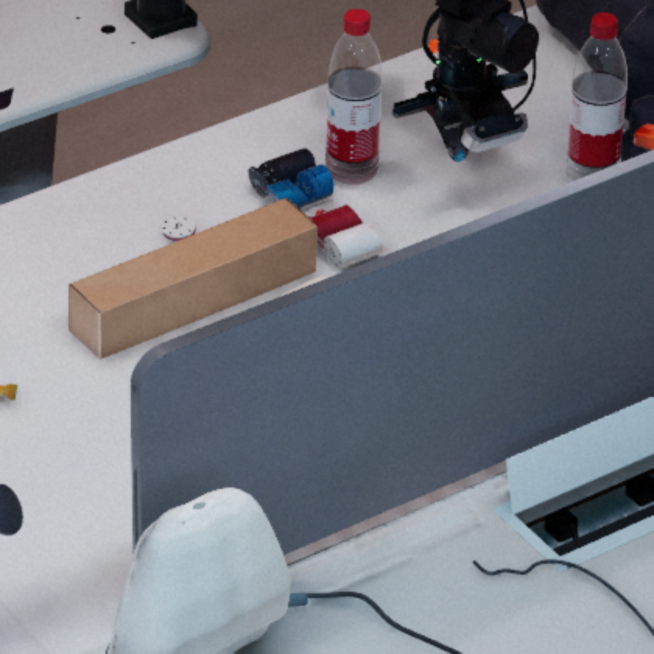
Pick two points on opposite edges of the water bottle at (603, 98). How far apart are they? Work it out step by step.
Real span ≈ 6.2 cm
Edges: (571, 95), (625, 100)
Apparent span = √((625 - 571)² + (100 - 95)²) = 54 px
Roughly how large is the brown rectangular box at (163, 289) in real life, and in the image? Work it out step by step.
Real span ≈ 30.7 cm
Edges: (68, 328), (317, 228)
Apparent span = √((317 - 68)² + (328 - 228)²) = 268 px
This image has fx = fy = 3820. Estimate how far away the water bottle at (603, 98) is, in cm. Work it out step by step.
Distance = focal length · real span / apparent span = 3820 · 6.2 / 54 = 438.6 cm
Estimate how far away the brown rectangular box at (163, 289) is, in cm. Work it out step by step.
Distance = focal length · real span / apparent span = 3820 · 30.7 / 268 = 437.6 cm
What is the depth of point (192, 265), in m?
4.26
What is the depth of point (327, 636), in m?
3.88
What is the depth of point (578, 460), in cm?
404.3
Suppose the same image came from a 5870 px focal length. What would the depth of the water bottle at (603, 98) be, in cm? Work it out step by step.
Distance = focal length · real span / apparent span = 5870 · 6.2 / 54 = 674.0 cm
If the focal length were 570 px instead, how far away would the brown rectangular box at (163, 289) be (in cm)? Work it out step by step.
Distance = focal length · real span / apparent span = 570 · 30.7 / 268 = 65.3 cm
